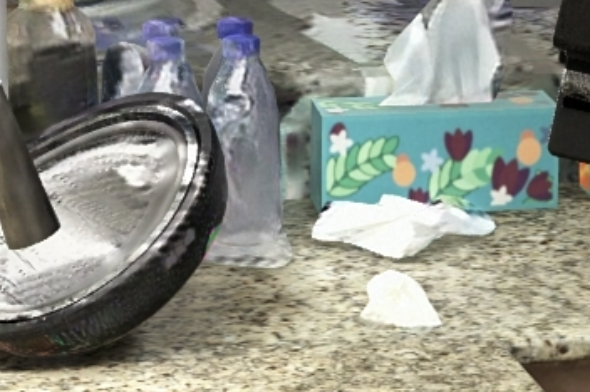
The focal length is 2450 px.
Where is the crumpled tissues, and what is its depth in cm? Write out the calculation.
Position in the image: (455, 215)
Edge pixels: (315, 224), (494, 228)
Size in pixels = √((494 − 315)² + (228 − 224)²) = 179 px
Actual size ≈ 16.0 cm
Distance from the camera = focal length × actual size ÷ size in pixels = 2450 × 16.0 ÷ 179 = 219.0 cm
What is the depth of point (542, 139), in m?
2.23
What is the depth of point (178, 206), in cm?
180.1
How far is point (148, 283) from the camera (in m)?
1.77
